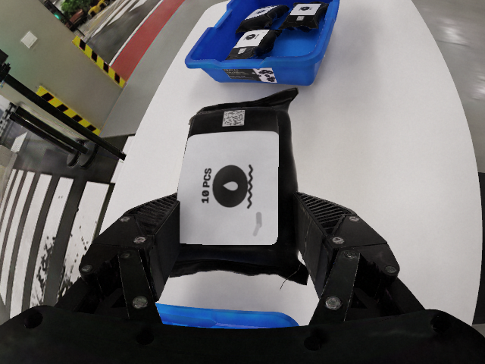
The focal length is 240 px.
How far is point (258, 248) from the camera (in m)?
0.119
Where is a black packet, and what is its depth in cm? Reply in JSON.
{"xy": [229, 149], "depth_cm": 13.3}
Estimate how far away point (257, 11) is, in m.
0.425
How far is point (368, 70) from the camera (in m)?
0.311
